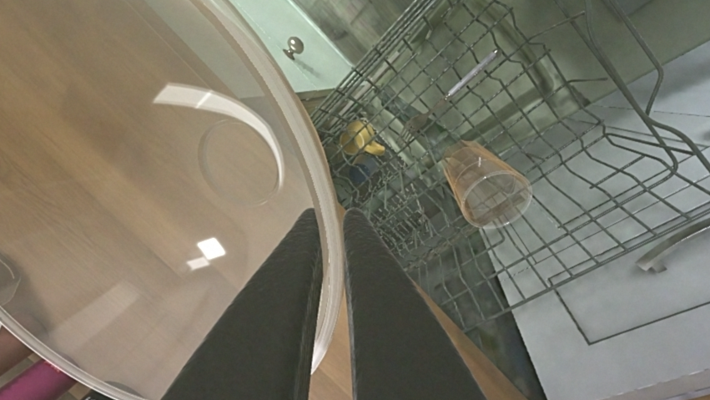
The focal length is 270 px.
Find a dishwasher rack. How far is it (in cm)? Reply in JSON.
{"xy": [415, 172], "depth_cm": 48.2}
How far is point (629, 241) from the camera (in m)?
0.377
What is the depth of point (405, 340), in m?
0.036
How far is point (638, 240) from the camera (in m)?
0.370
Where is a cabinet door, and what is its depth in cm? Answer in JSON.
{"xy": [263, 3], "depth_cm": 62.3}
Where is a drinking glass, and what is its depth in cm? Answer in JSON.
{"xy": [484, 207], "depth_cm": 39.4}
